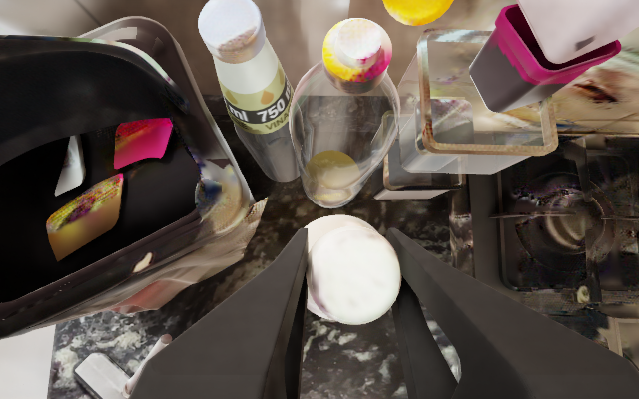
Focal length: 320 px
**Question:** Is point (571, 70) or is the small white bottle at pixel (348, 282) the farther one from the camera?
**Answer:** Point (571, 70), I'd say.

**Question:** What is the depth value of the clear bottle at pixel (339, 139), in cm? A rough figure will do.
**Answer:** Looks like 17 cm.

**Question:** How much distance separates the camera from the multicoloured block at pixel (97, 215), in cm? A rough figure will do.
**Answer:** Somewhere near 26 cm.

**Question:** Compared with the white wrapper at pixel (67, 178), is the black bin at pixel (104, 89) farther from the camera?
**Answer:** No.

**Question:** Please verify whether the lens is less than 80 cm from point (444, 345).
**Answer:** Yes.

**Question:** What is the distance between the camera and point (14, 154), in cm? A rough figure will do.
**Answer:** The camera is 20 cm from point (14, 154).

